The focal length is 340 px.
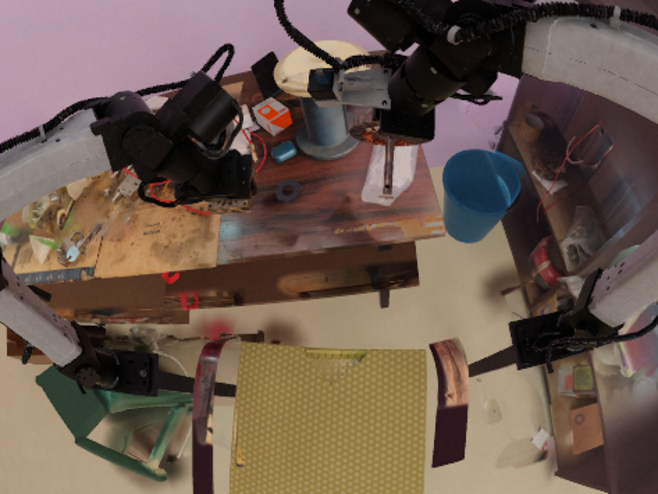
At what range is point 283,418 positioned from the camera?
2.457 ft

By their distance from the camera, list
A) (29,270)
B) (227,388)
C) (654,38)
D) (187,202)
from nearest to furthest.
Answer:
1. (654,38)
2. (187,202)
3. (29,270)
4. (227,388)

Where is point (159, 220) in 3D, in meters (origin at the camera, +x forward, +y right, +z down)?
(0.689, -0.376, -0.054)

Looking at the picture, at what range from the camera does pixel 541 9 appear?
0.461 feet

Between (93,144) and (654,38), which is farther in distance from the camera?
(93,144)

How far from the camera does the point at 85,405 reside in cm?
85.7

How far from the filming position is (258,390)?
0.786 m

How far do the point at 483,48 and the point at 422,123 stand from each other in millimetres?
169

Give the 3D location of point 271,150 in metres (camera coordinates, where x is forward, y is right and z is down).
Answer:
(0.703, -0.124, -0.204)

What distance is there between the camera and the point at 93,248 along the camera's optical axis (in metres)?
0.689

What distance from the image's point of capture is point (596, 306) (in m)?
0.314

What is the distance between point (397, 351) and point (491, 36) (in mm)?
722

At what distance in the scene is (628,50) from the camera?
4.90 inches

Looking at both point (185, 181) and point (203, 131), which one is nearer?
point (203, 131)

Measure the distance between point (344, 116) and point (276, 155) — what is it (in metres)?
0.164

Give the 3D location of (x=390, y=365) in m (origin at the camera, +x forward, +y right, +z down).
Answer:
(0.770, 0.142, 0.283)

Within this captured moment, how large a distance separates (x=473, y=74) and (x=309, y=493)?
854mm

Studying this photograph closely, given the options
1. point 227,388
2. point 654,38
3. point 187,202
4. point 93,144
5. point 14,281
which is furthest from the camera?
point 227,388

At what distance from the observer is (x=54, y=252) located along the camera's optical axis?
70.9 centimetres

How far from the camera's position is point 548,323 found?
1.501 feet

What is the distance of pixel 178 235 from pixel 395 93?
20.80 inches

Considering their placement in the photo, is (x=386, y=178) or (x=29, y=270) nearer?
(x=386, y=178)

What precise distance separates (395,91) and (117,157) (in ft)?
0.961
